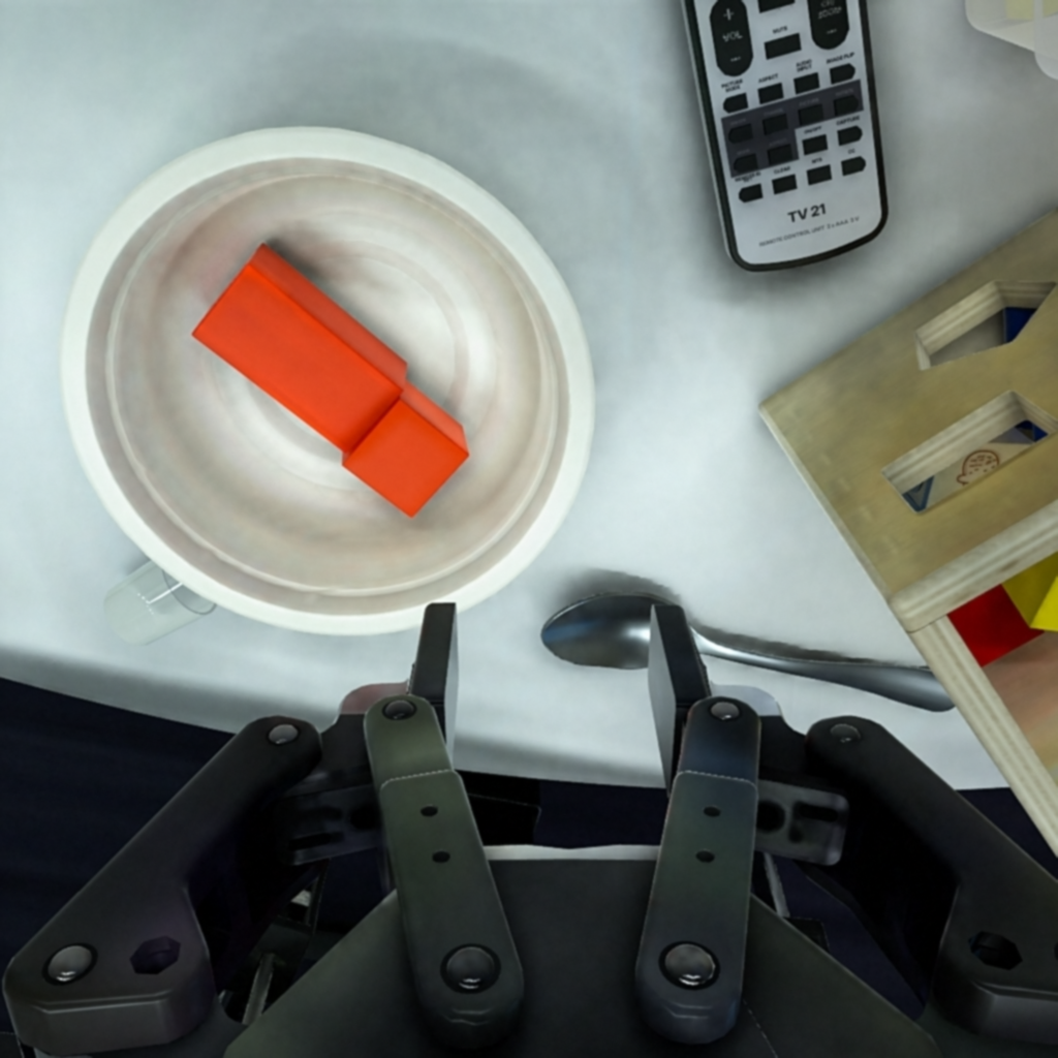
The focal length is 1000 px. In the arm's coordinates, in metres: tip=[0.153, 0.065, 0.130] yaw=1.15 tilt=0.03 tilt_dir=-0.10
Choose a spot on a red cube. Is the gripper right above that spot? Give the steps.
Red cube: at (401, 447)
Spot straight below the gripper: (543, 456)
Offset right in the picture ≈ -0.045 m
Offset up in the picture ≈ -0.002 m
Picture right, in the arm's axes = (cos(yaw), sin(yaw)) = (cos(1.15), sin(1.15)) = (0.408, 0.913)
Picture up, in the arm's axes = (-sin(yaw), cos(yaw)) = (-0.913, 0.408)
Move = offset right × picture right + offset up × picture up = -0.045 × (0.408, 0.913) + (-0.002) × (-0.913, 0.408) = (-0.017, -0.042) m
New position = tip + move = (0.153, 0.065) + (-0.017, -0.042) = (0.136, 0.023) m
Length of the move = √((-0.017)² + (-0.042)²) = 0.045 m
Lined up (within 0.02 m)? 0.045 ≥ 0.02, so no
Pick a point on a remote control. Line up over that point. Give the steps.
Remote control: at (783, 131)
Spot straight below the gripper: (543, 456)
Offset right in the picture ≈ 0.071 m
Offset up in the picture ≈ 0.092 m
Picture right, in the arm's axes = (cos(yaw), sin(yaw)) = (cos(1.15), sin(1.15)) = (0.408, 0.913)
Picture up, in the arm's axes = (-sin(yaw), cos(yaw)) = (-0.913, 0.408)
Move = offset right × picture right + offset up × picture up = 0.071 × (0.408, 0.913) + 0.092 × (-0.913, 0.408) = (-0.055, 0.102) m
New position = tip + move = (0.153, 0.065) + (-0.055, 0.102) = (0.098, 0.167) m
Length of the move = √((-0.055)² + 0.102²) = 0.116 m
Lined up before moving (within 0.02 m)? 0.116 ≥ 0.02, so no
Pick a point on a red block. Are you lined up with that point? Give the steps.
Red block: at (297, 333)
Spot straight below the gripper: (543, 456)
Offset right in the picture ≈ -0.075 m
Offset up in the picture ≈ 0.035 m
Picture right, in the arm's axes = (cos(yaw), sin(yaw)) = (cos(1.15), sin(1.15)) = (0.408, 0.913)
Picture up, in the arm's axes = (-sin(yaw), cos(yaw)) = (-0.913, 0.408)
Move = offset right × picture right + offset up × picture up = -0.075 × (0.408, 0.913) + 0.035 × (-0.913, 0.408) = (-0.063, -0.054) m
New position = tip + move = (0.153, 0.065) + (-0.063, -0.054) = (0.090, 0.011) m
Length of the move = √((-0.063)² + (-0.054)²) = 0.083 m
Lined up (within 0.02 m)? 0.083 ≥ 0.02, so no
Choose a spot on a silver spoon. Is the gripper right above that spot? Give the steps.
Silver spoon: at (623, 636)
Spot straight below the gripper: (543, 456)
Offset right in the picture ≈ 0.033 m
Offset up in the picture ≈ -0.096 m
Picture right, in the arm's axes = (cos(yaw), sin(yaw)) = (cos(1.15), sin(1.15)) = (0.408, 0.913)
Picture up, in the arm's axes = (-sin(yaw), cos(yaw)) = (-0.913, 0.408)
Move = offset right × picture right + offset up × picture up = 0.033 × (0.408, 0.913) + (-0.096) × (-0.913, 0.408) = (0.101, -0.009) m
New position = tip + move = (0.153, 0.065) + (0.101, -0.009) = (0.254, 0.056) m
Length of the move = √(0.101² + (-0.009)²) = 0.101 m
Lined up (within 0.02 m)? 0.101 ≥ 0.02, so no
